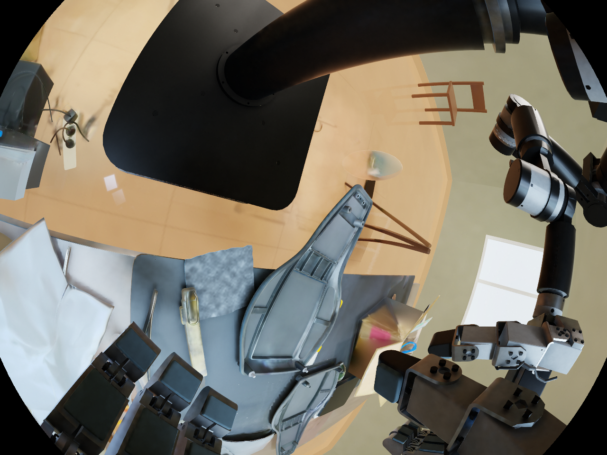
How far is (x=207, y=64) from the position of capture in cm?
41.7

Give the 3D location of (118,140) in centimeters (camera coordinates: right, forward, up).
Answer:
(-37.9, 33.3, 17.8)

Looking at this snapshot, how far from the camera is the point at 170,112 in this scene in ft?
1.301

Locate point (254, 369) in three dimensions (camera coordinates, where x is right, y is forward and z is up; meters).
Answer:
(-0.065, 0.255, -0.187)

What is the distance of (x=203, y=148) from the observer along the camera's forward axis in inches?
18.66

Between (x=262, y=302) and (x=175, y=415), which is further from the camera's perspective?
(x=262, y=302)

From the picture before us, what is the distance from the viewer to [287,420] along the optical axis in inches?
14.22

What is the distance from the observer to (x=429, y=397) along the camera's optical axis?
0.243 feet

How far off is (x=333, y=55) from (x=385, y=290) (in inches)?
21.02

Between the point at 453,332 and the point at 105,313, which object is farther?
the point at 453,332

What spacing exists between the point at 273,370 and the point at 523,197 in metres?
0.410

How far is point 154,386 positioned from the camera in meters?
0.087

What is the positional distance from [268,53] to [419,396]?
49.2 centimetres

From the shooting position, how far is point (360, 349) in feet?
1.558

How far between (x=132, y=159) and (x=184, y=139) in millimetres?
128

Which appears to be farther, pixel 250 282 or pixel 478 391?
pixel 250 282

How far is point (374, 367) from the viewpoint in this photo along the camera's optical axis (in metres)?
0.393
